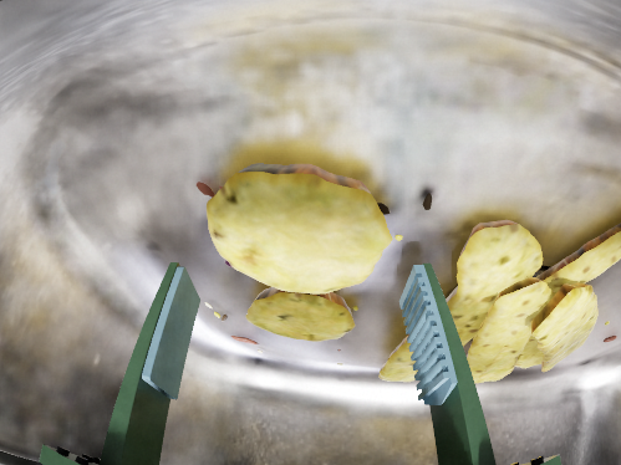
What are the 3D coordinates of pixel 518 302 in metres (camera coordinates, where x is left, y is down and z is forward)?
(-0.105, 0.036, 0.117)

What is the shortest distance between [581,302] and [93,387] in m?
0.31

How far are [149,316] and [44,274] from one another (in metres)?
0.10

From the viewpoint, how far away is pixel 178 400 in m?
0.22

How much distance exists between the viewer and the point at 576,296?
0.322ft

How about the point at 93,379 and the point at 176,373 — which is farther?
the point at 93,379

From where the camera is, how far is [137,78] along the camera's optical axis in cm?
7.3

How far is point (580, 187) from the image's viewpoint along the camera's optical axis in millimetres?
82

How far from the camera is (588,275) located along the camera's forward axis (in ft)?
0.34

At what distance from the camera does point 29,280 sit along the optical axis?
101 millimetres

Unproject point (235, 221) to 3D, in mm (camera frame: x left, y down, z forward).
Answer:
(29, -4, 110)

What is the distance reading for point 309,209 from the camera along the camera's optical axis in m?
0.10

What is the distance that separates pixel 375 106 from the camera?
8.0cm

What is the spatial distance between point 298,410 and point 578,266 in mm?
270

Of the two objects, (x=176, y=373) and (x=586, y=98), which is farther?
(x=176, y=373)

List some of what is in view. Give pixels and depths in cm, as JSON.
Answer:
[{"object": "yellow speckled slice", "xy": [495, 340], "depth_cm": 14.6}]

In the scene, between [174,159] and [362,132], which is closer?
[362,132]

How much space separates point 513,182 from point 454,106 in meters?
0.04
